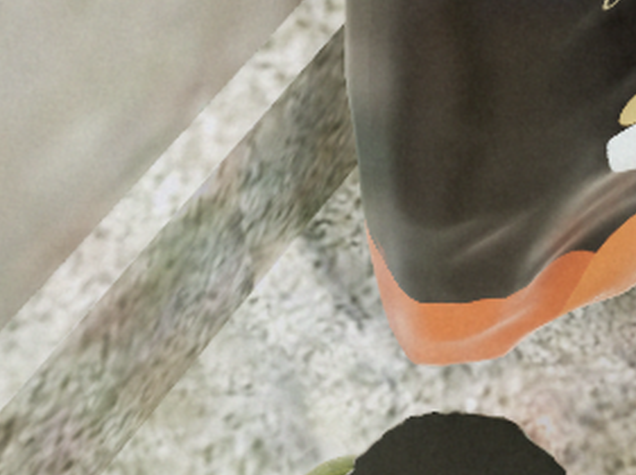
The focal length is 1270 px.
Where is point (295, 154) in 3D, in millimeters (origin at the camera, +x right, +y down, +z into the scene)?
(-9, -33, 515)

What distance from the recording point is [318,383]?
0.529 metres

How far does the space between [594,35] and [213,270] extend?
0.206m

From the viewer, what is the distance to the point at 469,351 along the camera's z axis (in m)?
0.499

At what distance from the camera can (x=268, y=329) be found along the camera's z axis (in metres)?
0.543

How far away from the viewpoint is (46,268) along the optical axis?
0.441 meters

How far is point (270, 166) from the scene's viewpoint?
500 mm

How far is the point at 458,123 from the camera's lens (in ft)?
1.212

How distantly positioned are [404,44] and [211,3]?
0.109 m

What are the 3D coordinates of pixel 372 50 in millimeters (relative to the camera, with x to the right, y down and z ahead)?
(16, -55, 376)

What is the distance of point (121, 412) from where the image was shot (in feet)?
1.649

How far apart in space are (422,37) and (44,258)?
163 mm

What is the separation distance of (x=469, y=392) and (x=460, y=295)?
0.270 feet

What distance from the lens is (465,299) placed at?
456 millimetres

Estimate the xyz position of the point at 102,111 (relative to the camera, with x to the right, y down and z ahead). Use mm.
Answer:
(-70, -41, 420)

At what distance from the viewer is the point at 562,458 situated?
1.656 feet
